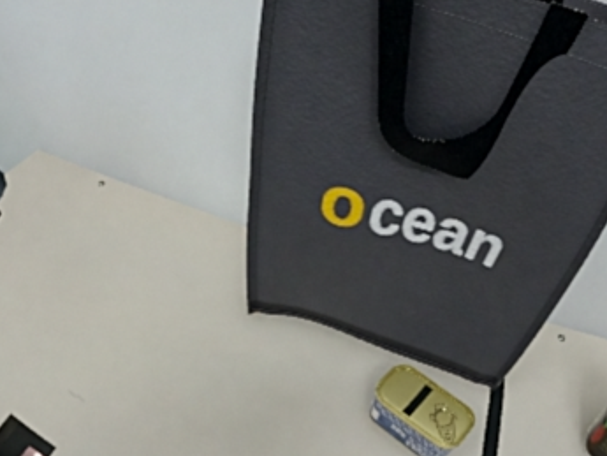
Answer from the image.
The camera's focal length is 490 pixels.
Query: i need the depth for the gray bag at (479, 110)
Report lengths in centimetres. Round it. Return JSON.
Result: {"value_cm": 31}
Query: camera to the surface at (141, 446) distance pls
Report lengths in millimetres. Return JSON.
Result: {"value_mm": 412}
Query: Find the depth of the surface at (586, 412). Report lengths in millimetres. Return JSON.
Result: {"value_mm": 474}
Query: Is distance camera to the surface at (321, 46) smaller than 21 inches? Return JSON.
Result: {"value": true}
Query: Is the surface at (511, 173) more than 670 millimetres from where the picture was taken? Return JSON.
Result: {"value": false}
